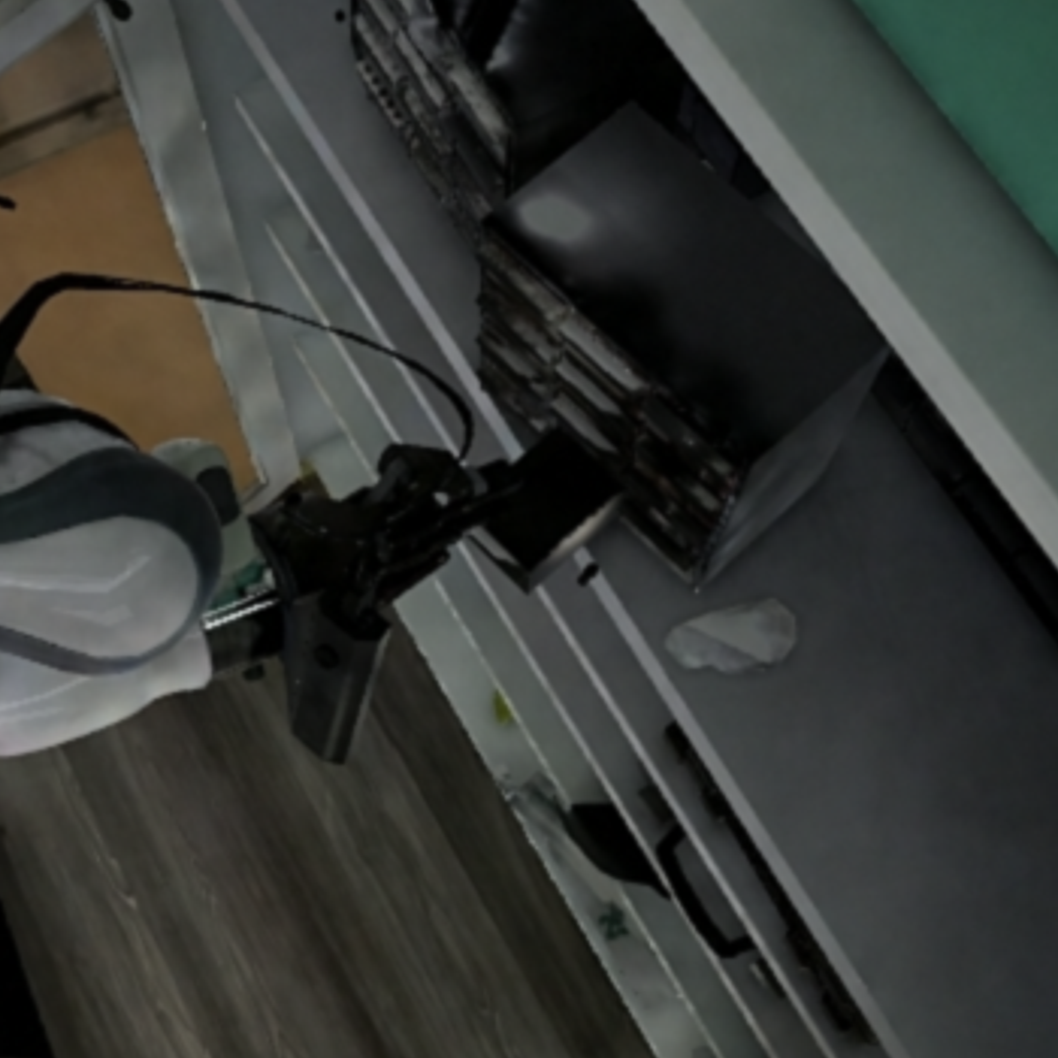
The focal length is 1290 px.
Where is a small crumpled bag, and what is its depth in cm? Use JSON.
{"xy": [760, 630], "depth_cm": 89.3}
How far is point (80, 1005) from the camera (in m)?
1.924
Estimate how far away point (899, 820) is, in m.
0.860
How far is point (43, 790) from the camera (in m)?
2.018
